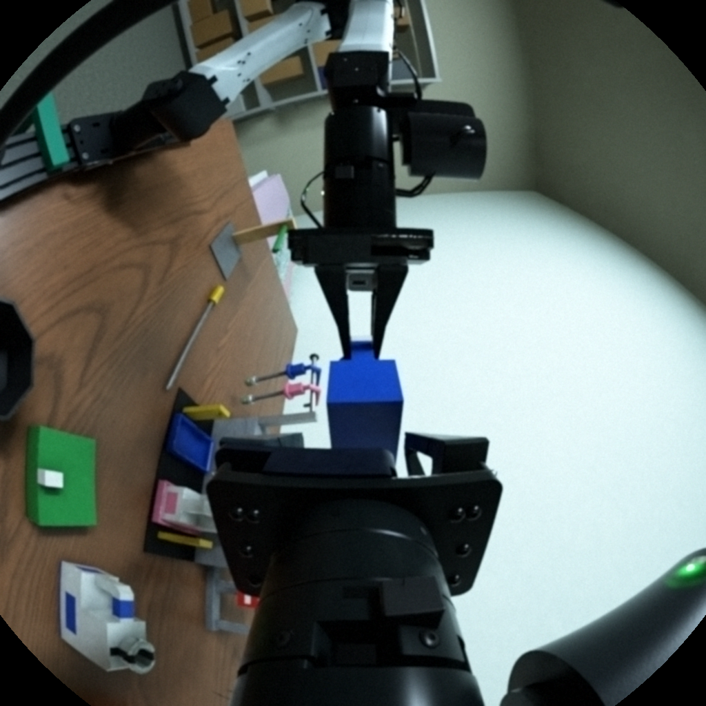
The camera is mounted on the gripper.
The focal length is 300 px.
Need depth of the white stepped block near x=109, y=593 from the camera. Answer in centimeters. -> 14.9 cm.
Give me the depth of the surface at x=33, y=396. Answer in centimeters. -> 16.5 cm.
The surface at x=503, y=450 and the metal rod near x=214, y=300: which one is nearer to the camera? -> The metal rod near x=214, y=300.
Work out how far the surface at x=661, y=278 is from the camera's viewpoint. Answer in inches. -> 39.9 in.
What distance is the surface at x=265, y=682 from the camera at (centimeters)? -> 2.9 cm.
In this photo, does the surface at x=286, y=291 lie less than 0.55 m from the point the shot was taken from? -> No.
